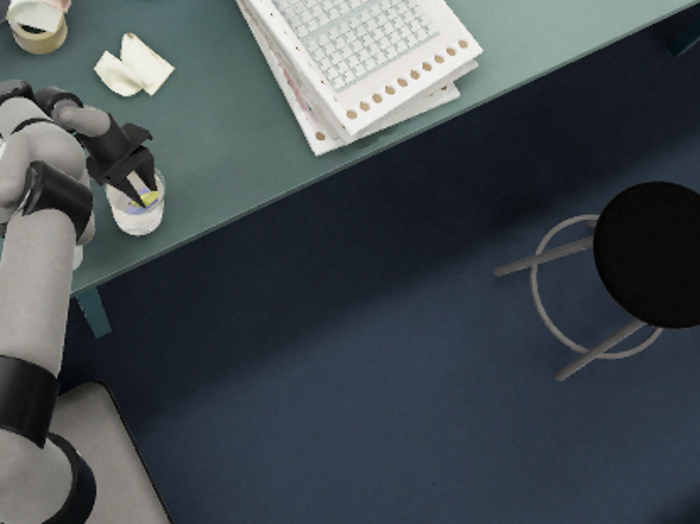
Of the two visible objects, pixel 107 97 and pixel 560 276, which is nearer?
pixel 107 97

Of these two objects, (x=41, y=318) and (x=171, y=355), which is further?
(x=171, y=355)

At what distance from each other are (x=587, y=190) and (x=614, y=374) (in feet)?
1.611

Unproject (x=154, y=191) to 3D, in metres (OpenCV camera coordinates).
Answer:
(-0.283, -0.101, 1.277)

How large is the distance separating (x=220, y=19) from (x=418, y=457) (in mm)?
1155

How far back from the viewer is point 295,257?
2226mm

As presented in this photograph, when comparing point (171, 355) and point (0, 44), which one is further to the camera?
point (171, 355)

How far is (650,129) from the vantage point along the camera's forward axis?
2.516m

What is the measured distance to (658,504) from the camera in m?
2.252

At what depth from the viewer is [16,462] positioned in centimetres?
72.3

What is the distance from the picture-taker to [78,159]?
0.933m

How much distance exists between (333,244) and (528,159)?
590mm

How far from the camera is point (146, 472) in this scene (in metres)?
1.933

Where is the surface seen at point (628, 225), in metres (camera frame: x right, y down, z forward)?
(0.579, -0.077, 1.901)

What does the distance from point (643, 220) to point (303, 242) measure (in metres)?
0.802

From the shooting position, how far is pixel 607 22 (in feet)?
5.533

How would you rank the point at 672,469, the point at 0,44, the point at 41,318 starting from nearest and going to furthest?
the point at 41,318 → the point at 0,44 → the point at 672,469

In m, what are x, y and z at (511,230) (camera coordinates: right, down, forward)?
(0.419, -0.083, 2.358)

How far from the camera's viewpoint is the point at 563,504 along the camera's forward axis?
7.237 feet

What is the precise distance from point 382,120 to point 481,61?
250 millimetres

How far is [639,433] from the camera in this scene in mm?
2288

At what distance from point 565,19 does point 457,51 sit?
273mm

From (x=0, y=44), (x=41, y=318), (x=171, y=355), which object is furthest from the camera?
(x=171, y=355)
